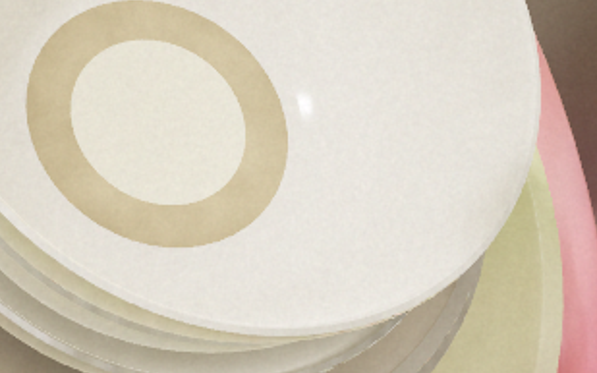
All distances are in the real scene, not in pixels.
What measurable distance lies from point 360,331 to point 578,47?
0.164m

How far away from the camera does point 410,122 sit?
0.403m

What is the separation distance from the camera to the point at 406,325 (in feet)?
1.344

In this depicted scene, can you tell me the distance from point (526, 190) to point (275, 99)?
77 millimetres

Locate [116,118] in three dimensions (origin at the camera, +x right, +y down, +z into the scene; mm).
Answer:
(-39, -15, 396)

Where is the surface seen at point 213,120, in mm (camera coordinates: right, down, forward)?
(-19, -14, 405)

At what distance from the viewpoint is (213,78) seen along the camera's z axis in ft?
1.344

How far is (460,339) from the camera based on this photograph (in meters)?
0.456

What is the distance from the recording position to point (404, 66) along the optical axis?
1.336 ft

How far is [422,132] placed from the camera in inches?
15.74

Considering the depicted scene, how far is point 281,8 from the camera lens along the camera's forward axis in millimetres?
417

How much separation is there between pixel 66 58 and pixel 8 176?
0.119 ft

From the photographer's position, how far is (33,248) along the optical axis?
0.325m

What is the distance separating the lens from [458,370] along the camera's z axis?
0.451 m

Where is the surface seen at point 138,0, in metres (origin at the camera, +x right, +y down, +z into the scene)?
(-0.036, -0.041, 0.410)
